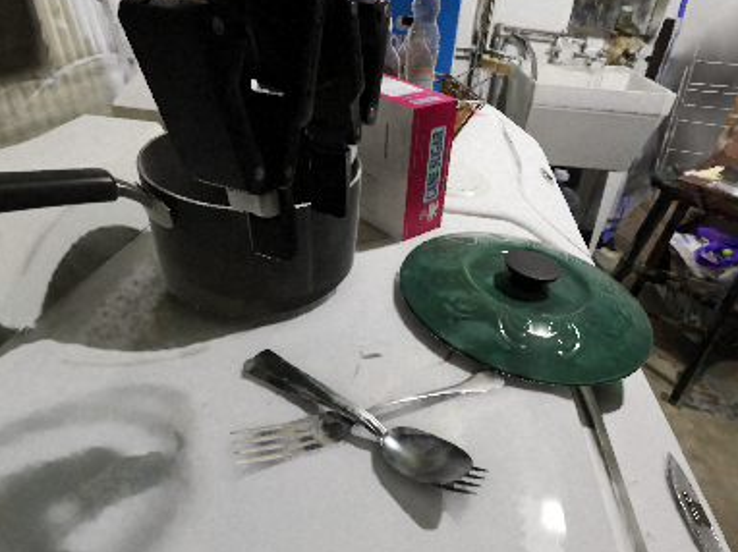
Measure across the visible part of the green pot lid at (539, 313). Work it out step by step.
Physical size ≈ 23.2 cm
Edges: (400, 267), (650, 350)
Size in the image = √((650 - 400)² + (350 - 267)²) = 263 px
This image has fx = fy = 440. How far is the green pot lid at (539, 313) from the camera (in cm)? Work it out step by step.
Distance = focal length × physical size / size in the image = 440 × 23.2 / 263 = 38.8 cm
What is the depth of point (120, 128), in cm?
51.9
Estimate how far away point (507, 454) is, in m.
0.283
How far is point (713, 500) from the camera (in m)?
1.281
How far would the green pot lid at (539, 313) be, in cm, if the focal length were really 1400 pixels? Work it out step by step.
Distance = focal length × physical size / size in the image = 1400 × 23.2 / 263 = 123.5 cm
